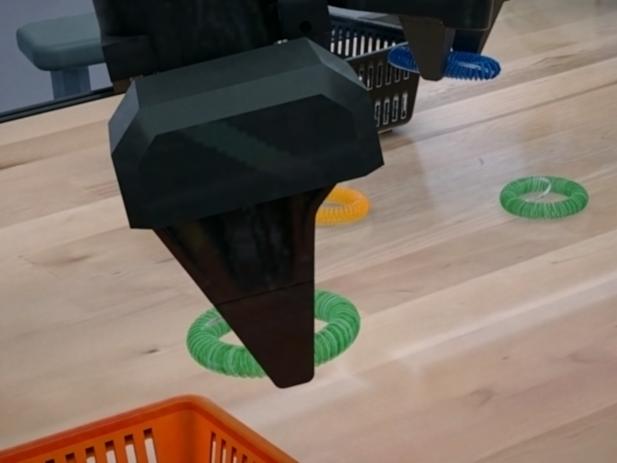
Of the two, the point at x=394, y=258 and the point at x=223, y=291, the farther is the point at x=394, y=258.
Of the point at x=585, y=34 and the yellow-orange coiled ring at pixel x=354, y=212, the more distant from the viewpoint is the point at x=585, y=34.
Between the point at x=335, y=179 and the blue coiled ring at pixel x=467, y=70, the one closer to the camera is the point at x=335, y=179.
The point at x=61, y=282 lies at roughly 0.876m from the camera.
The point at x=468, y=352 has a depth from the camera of 0.763m.
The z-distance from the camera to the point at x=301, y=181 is 0.420m.
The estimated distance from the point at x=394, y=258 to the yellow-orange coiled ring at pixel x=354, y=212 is 0.055m.
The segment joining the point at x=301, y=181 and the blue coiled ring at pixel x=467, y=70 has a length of 0.496m.
